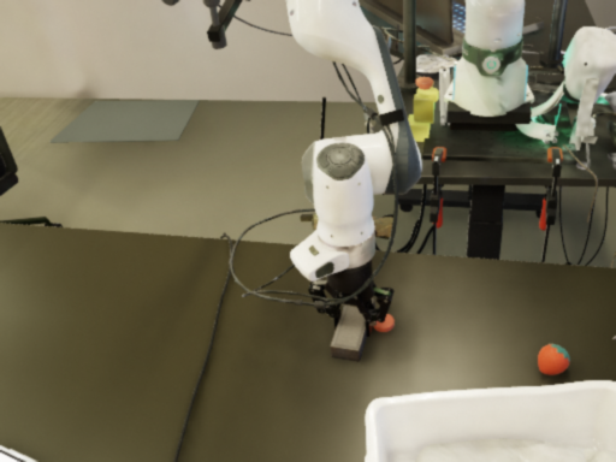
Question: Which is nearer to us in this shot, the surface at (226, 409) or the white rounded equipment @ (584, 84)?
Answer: surface at (226, 409)

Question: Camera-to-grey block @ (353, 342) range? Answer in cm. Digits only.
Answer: 113.2

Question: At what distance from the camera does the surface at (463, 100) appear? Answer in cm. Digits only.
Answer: 142.8

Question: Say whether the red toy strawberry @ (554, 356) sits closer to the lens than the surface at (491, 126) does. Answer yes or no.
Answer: yes

